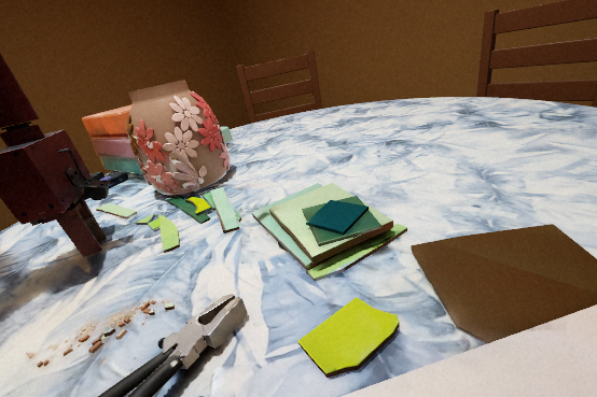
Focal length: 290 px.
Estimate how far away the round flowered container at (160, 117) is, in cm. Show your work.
Actual span: about 18.2 cm
Edges: (158, 85), (193, 191)
Span in pixels = sqrt((193 - 158)^2 + (191 - 85)^2) = 112 px
Distance from the camera = focal length * actual span / span in pixels = 290 * 18.2 / 112 = 47.1 cm
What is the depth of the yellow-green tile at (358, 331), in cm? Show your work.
Actual span: about 6.6 cm
Edges: (315, 364), (385, 312)
Span in pixels = sqrt((385 - 315)^2 + (364 - 312)^2) = 87 px
Distance from the camera = focal length * actual span / span in pixels = 290 * 6.6 / 87 = 22.0 cm
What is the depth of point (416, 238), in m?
0.30
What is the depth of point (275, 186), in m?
0.49
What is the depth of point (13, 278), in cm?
39.0
